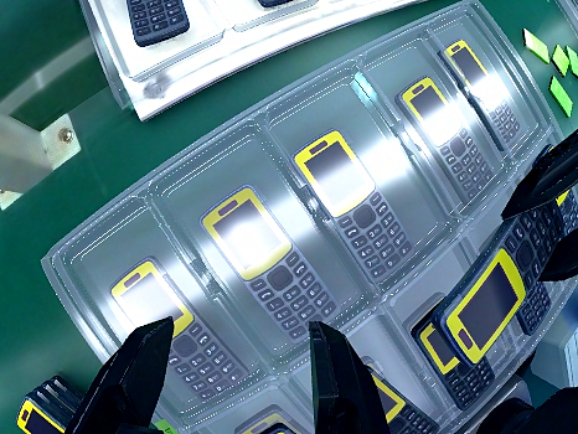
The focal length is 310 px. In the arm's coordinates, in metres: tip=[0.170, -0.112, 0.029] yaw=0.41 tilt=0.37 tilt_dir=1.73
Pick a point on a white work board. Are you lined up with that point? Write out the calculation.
White work board: pixel (221, 71)
Where the gripper would land: (242, 287)
Error right in the image ≈ -0.019 m
Error up in the image ≈ 0.164 m
Image right, in the arm's axes = (cos(yaw), sin(yaw)) = (cos(0.41), sin(0.41)) = (0.917, 0.399)
Image up, in the arm's axes = (-sin(yaw), cos(yaw)) = (-0.399, 0.917)
Move = error right × image right + error up × image up = -0.019 × (0.917, 0.399) + 0.164 × (-0.399, 0.917) = (-0.083, 0.143) m
Target = tip + move = (0.170, -0.112) + (-0.083, 0.143) = (0.087, 0.031) m
Distance to move = √((-0.083)² + 0.143²) = 0.165 m
Lined up (within 0.02 m)? 0.165 ≥ 0.02, so no
